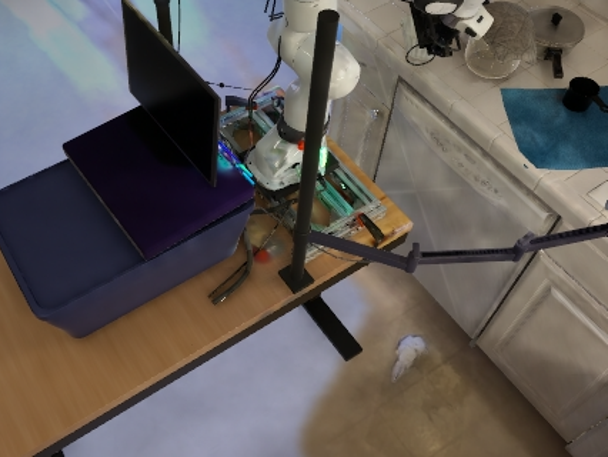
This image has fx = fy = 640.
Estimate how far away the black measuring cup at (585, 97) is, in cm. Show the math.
Physical size ≈ 9.3 cm
Edges: (585, 77), (585, 111)
Size in pixels = 111 - 77 = 34 px
Depth = focal length * physical size / size in pixels = 640 * 9.3 / 34 = 175.1 cm
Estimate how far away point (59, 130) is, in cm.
294.9
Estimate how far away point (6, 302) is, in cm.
151.3
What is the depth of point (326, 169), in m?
1.656
